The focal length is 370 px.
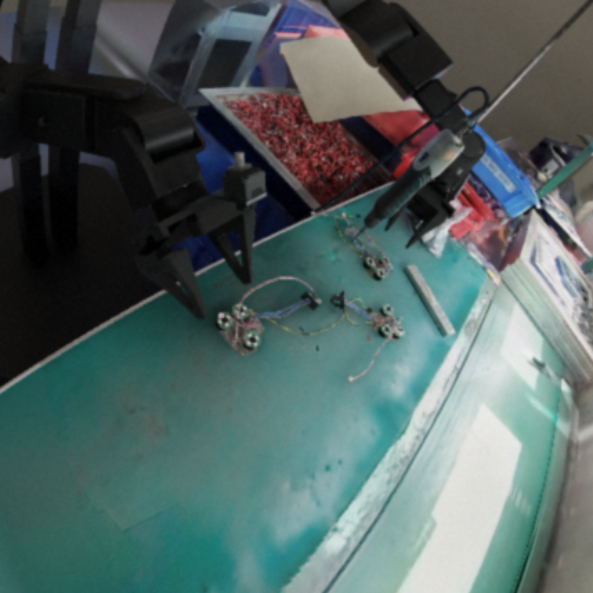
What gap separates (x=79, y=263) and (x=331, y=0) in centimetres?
85.9

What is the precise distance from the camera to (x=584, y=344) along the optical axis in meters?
0.72

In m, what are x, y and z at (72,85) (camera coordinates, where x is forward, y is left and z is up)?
(0.281, 0.227, 0.213)

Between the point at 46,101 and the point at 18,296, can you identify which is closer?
the point at 46,101

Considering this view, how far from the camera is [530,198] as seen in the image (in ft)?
2.27

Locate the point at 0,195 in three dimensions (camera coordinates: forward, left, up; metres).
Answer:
(0.855, 0.916, 0.318)

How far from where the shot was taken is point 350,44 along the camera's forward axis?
0.89m

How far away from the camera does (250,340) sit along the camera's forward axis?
40.1 centimetres

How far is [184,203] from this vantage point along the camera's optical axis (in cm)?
31.4

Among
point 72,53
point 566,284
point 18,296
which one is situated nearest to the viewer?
point 72,53

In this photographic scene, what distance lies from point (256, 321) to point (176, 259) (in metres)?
0.16

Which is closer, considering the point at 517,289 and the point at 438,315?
the point at 438,315

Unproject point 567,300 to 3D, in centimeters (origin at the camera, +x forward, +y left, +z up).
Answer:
(81.2, -73.5, -0.4)

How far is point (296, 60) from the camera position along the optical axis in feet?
2.81

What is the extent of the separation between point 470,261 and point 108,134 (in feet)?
2.48

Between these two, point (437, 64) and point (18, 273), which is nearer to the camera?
point (437, 64)

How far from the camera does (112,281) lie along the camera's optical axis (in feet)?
2.97

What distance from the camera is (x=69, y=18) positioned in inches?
16.77

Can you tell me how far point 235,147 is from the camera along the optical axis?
2.530 ft

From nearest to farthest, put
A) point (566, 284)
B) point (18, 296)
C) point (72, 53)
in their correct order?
point (72, 53), point (18, 296), point (566, 284)

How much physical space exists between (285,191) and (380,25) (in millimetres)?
381

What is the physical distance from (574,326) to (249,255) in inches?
32.18

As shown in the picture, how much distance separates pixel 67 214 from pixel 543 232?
1426mm
